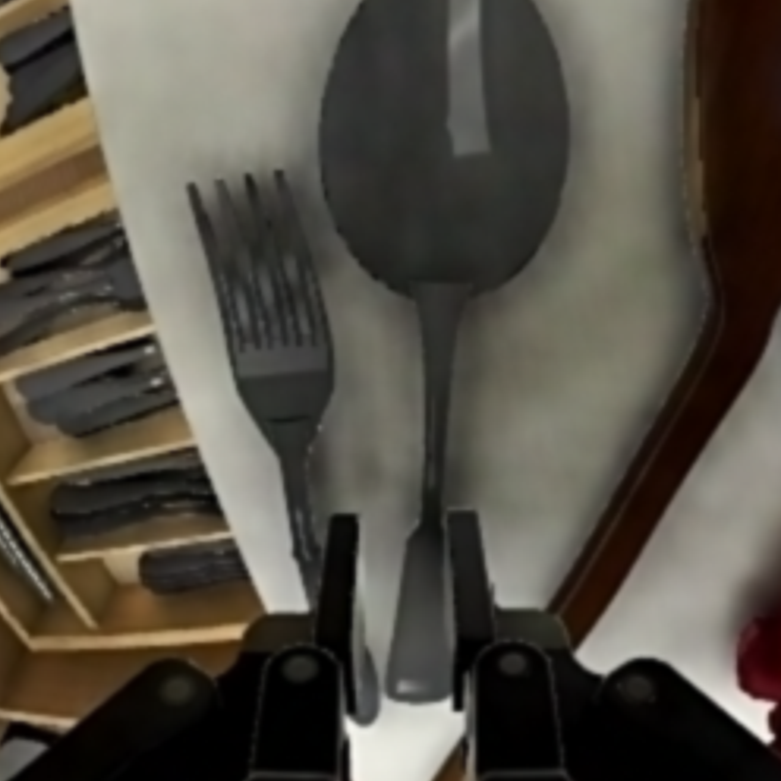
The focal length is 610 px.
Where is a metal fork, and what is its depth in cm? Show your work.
Location: (291, 417)
Endpoints: (239, 399), (333, 376)
Size in pixels = √((333 − 239)² + (399 − 376)²) = 97 px
Actual size ≈ 2.1 cm
Distance from the camera = focal length × actual size / size in pixels = 610 × 2.1 / 97 = 13.2 cm
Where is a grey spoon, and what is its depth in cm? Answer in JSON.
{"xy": [404, 190], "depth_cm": 10.9}
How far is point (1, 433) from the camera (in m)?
0.342
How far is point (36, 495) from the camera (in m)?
0.363
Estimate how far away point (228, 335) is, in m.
0.123
